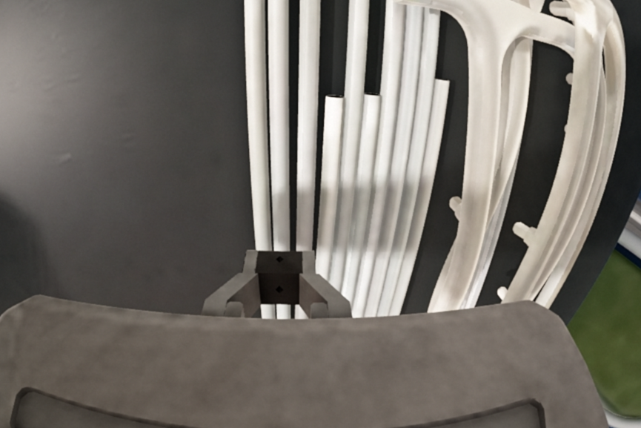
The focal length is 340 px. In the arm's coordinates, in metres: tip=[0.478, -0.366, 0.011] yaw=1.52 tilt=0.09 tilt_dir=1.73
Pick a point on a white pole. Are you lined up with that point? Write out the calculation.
White pole: at (258, 47)
Spot straight below the gripper: (276, 210)
Error right in the picture ≈ -0.008 m
Error up in the picture ≈ 0.089 m
Picture right, in the arm's axes = (cos(yaw), sin(yaw)) = (cos(1.52), sin(1.52)) = (0.051, 0.999)
Picture up, in the arm's axes = (-sin(yaw), cos(yaw)) = (-0.999, 0.051)
Move = error right × picture right + error up × picture up = -0.008 × (0.051, 0.999) + 0.089 × (-0.999, 0.051) = (-0.089, -0.003) m
New position = tip + move = (0.478, -0.366) + (-0.089, -0.003) = (0.389, -0.369) m
Distance to move = √((-0.089)² + (-0.003)²) = 0.089 m
Lined up (within 0.02 m)? 0.089 ≥ 0.02, so no
